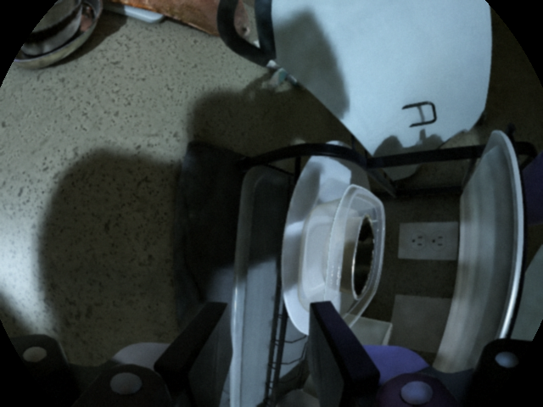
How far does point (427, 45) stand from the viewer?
97mm

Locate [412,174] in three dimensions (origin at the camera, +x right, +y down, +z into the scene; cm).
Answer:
(26.1, -5.4, 31.0)

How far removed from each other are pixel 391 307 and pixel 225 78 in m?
0.49

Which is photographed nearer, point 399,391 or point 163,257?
point 399,391

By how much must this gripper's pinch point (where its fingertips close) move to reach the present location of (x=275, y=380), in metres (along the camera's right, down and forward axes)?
(0.005, 0.170, 0.120)

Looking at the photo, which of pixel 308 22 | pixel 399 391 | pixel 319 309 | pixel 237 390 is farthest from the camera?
pixel 237 390

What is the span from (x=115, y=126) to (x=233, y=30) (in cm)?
16.2

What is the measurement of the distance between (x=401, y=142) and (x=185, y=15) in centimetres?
34.2

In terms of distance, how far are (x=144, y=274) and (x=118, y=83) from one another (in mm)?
213

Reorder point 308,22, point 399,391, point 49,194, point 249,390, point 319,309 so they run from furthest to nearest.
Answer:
point 249,390 → point 49,194 → point 308,22 → point 319,309 → point 399,391

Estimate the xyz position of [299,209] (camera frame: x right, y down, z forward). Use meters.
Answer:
(0.025, 0.005, 0.186)

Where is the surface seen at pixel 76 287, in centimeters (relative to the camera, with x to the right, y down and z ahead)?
(-19.0, 8.2, 12.1)

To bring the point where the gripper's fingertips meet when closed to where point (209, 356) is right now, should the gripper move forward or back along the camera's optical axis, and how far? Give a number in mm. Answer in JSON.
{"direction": "back", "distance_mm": 24}

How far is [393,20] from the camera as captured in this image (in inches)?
3.20

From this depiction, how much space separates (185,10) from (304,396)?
578 millimetres

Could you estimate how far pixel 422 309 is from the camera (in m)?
0.26

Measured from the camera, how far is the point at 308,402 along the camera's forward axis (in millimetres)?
189

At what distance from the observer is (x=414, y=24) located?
0.266 feet

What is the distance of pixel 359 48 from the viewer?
103 millimetres

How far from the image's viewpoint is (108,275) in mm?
148

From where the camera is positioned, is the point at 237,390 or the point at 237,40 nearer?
the point at 237,40

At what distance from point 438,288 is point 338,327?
1.198 ft

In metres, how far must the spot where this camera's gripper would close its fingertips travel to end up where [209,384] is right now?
0.03

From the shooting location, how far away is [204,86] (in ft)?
0.76

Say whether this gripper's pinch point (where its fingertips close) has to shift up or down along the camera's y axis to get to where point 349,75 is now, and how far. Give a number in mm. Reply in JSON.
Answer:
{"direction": "up", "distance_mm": 137}

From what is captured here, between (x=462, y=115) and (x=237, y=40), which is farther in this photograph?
(x=462, y=115)

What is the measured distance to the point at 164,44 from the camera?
0.18 m
